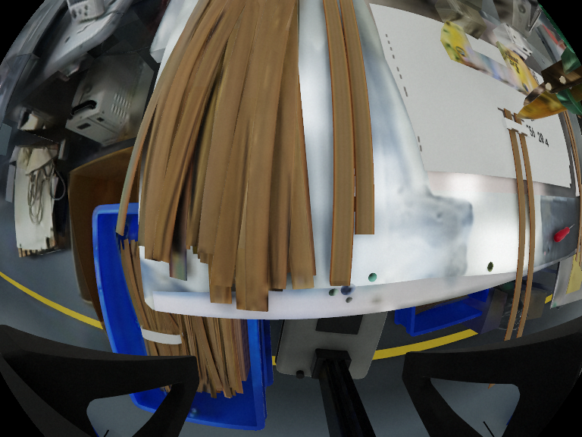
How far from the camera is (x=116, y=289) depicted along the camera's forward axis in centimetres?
45.4

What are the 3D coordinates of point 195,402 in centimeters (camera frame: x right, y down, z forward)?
(-27.9, 53.9, 46.9)

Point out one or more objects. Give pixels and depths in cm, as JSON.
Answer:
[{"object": "brown stick", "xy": [223, 132], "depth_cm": 16.8}]

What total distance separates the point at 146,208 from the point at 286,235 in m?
0.12

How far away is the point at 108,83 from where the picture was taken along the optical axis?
2.465 feet

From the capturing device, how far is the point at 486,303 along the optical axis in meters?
0.90

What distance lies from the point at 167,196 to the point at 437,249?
0.25 m

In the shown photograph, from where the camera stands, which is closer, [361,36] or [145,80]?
[361,36]

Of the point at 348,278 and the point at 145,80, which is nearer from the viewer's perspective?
the point at 348,278

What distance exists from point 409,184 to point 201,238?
0.19 m

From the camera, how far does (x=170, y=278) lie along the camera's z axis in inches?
7.32

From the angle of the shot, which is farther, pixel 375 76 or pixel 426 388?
pixel 375 76

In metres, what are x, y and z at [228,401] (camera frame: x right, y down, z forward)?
(-0.184, 0.538, 0.496)

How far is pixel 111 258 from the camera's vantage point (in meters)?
0.45

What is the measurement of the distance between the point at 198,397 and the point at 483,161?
84.2cm

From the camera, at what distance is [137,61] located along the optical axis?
923 mm

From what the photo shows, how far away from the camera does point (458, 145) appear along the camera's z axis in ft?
0.62

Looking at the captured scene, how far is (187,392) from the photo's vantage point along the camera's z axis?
6.2 cm
